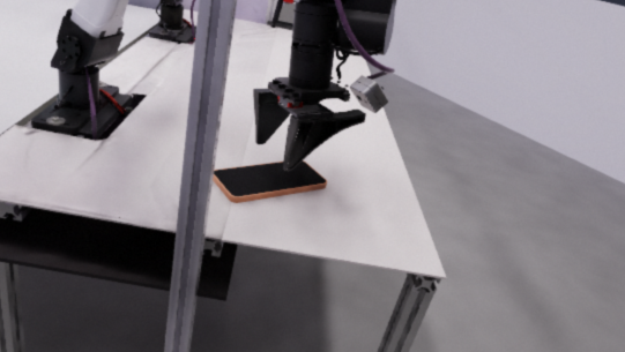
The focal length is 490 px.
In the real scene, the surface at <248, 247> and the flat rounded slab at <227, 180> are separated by 46.3 inches, point to point.
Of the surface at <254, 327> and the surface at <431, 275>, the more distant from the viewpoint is the surface at <254, 327>.
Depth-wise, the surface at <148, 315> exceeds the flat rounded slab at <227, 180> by 29.7 inches.
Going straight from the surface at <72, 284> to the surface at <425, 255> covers 48.4 inches.
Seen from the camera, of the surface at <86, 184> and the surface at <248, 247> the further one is the surface at <248, 247>.
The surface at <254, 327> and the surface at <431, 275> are 39.3 inches apart.
